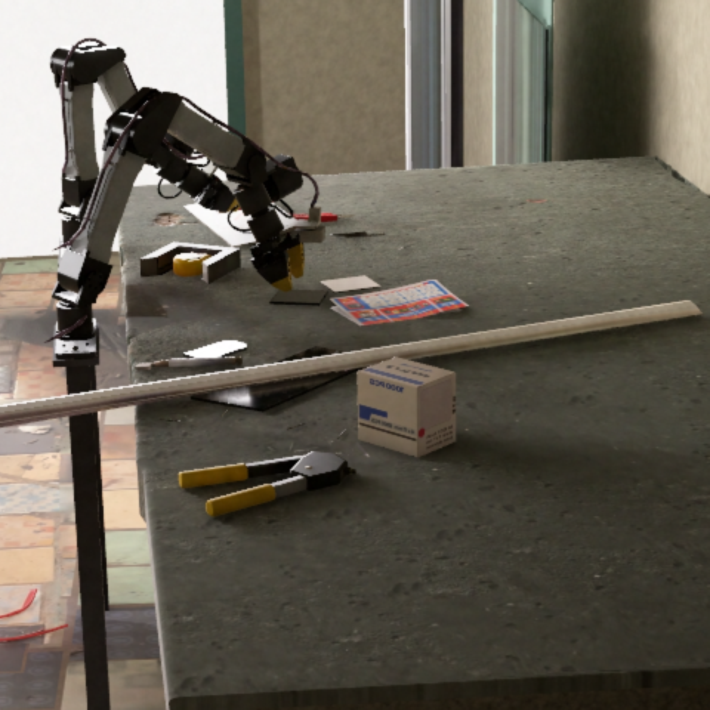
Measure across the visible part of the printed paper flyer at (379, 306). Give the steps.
True size ≈ 21.5 cm
Edge pixels: (338, 313), (452, 294)
Size in pixels = √((452 - 338)² + (313 - 294)²) = 116 px
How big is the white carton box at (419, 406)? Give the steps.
True size ≈ 14.2 cm
Edge pixels: (357, 406), (455, 406)
Size in pixels = 455 - 357 = 98 px
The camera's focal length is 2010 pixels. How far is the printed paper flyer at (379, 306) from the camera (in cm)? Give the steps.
Depth = focal length × true size / size in pixels = 2010 × 21.5 / 116 = 372.5 cm
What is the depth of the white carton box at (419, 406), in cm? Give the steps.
Depth = focal length × true size / size in pixels = 2010 × 14.2 / 98 = 291.2 cm
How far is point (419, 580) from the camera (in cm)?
251.2
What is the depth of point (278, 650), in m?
2.35
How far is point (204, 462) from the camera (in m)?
2.94
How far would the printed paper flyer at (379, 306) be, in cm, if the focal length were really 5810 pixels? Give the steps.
Depth = focal length × true size / size in pixels = 5810 × 21.5 / 116 = 1076.9 cm
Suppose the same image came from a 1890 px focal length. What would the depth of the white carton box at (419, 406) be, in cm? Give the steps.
Depth = focal length × true size / size in pixels = 1890 × 14.2 / 98 = 273.9 cm
